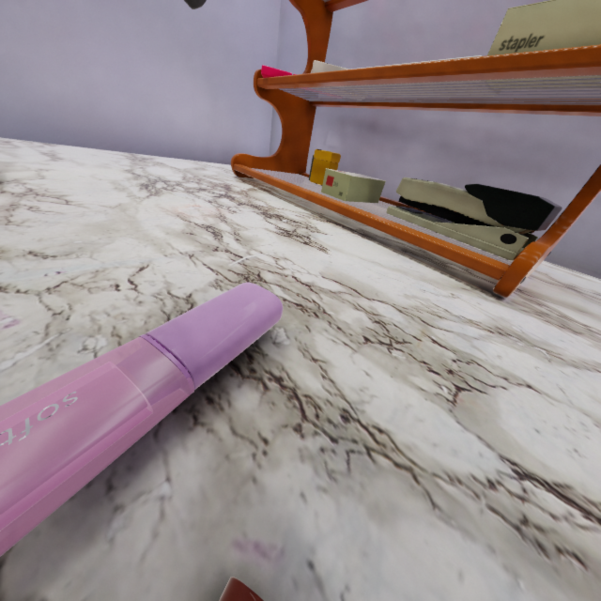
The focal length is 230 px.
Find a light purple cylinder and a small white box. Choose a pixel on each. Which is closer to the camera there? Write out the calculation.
Light purple cylinder: at (220, 337), depth: about 7.1 cm
Small white box: at (355, 188), depth: about 32.5 cm
Depths: 7.1 < 32.5
Closer: light purple cylinder
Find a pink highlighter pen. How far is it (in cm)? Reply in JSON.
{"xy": [70, 437], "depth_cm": 4.5}
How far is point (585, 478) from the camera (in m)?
0.074
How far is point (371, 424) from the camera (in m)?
0.076
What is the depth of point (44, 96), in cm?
41.1
